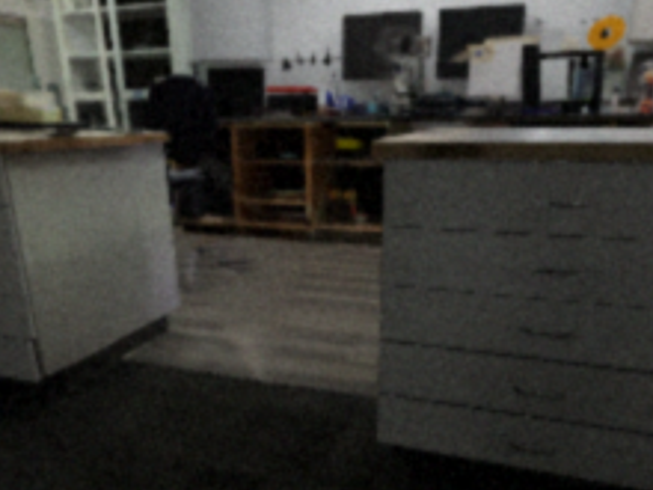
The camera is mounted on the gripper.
Q1. Find the distance between the spot at (129, 429) and the spot at (25, 301). Give it in feet. Digits only.
A1. 1.7

Q2. How far into the scene is the spot at (31, 191), counting from the camera? Give it in feet. Digits only.
A2. 5.9

Q3. How far back from the lens is the spot at (25, 206)? Give it in feet. Digits only.
A3. 5.8

Q4. Give the 3D distance separating the spot at (25, 206) and the spot at (313, 435). Give it in feet. Digits only.
A4. 3.7

Q5. depth of the spot at (25, 301)
Give it in feet. Digits only.
A5. 5.8

Q6. the camera and the spot at (262, 435) more than 10 feet apart? Return a boolean.
A6. false

Q7. Please tell me the depth of the spot at (129, 429) as seen from the camera. Give it in feet. Digits only.
A7. 5.6

Q8. How far apart, point to point, are the spot at (31, 191) and the spot at (262, 435)? Give it in feet. Digits only.
A8. 3.4

